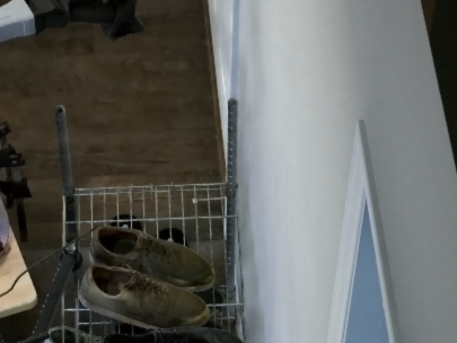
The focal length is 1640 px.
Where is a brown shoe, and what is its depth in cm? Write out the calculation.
Location: (159, 302)
Edge pixels: (83, 279), (207, 320)
Apparent size = √((207 − 83)² + (320 − 279)²) = 131 px
Physical size ≈ 28.4 cm
Distance = focal length × physical size ÷ apparent size = 1640 × 28.4 ÷ 131 = 355.5 cm
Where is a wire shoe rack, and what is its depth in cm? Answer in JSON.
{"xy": [229, 280], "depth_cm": 409.9}
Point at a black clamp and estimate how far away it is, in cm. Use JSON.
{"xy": [16, 160], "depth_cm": 355.8}
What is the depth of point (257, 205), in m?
3.537
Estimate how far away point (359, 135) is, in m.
1.922
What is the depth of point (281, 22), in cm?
283.8
